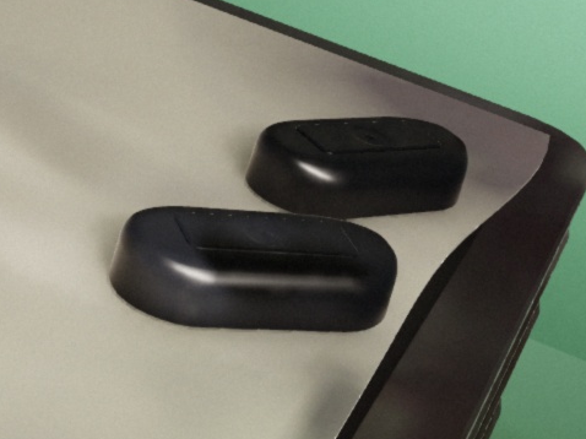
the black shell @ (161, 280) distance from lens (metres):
0.29
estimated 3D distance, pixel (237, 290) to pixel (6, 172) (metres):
0.07
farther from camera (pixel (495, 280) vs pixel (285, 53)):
pixel (285, 53)
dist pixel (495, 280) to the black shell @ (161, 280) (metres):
0.09
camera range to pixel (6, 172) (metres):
0.33
